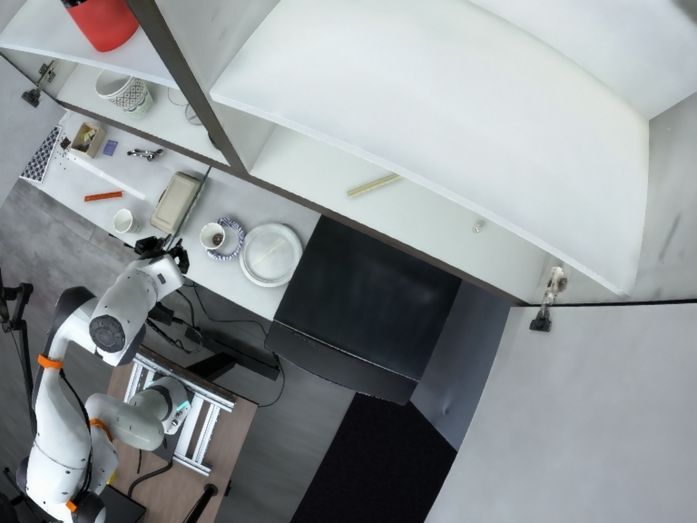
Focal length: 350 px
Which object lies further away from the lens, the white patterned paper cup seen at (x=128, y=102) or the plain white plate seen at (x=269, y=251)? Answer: The plain white plate.
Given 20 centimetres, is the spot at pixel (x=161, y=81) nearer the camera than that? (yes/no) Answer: No.
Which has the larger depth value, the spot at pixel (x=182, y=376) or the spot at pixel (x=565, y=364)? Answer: The spot at pixel (x=182, y=376).
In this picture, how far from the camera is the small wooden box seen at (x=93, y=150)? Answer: Roughly 119.8 centimetres.
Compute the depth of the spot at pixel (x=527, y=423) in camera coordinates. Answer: Roughly 44.1 centimetres.
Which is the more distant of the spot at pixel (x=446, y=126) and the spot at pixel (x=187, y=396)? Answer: The spot at pixel (x=187, y=396).
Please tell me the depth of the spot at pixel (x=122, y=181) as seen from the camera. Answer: Roughly 121.9 centimetres.
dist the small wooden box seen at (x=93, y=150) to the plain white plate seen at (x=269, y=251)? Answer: Roughly 95.9 centimetres.
